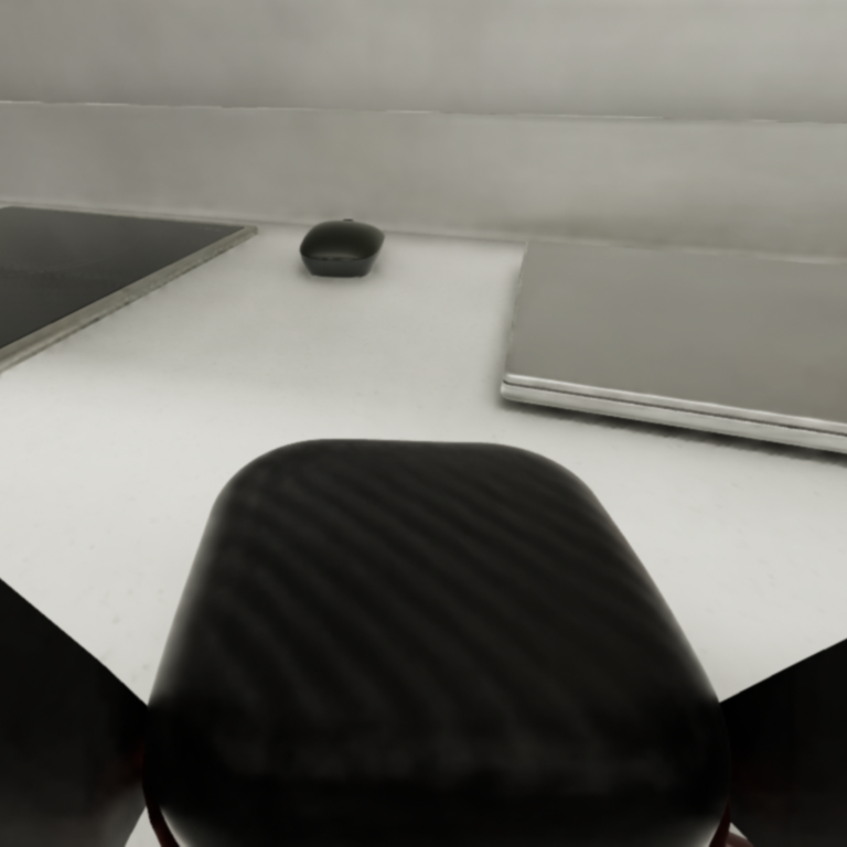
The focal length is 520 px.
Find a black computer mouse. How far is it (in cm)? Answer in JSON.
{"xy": [340, 245], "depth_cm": 37.6}
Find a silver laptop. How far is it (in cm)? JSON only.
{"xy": [760, 364], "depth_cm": 23.1}
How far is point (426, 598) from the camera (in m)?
0.07
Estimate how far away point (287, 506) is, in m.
0.08
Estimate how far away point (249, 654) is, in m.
0.06
